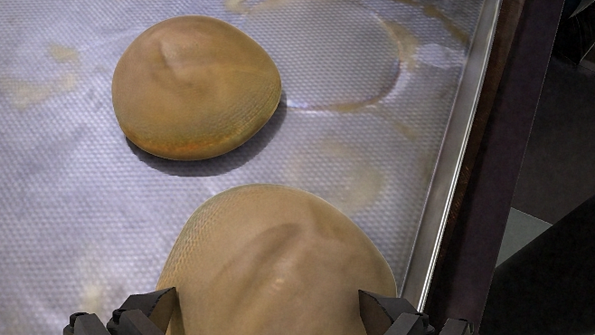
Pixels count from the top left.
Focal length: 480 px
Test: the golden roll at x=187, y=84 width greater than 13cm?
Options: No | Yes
No
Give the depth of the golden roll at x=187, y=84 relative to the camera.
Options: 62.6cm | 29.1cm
29.1cm
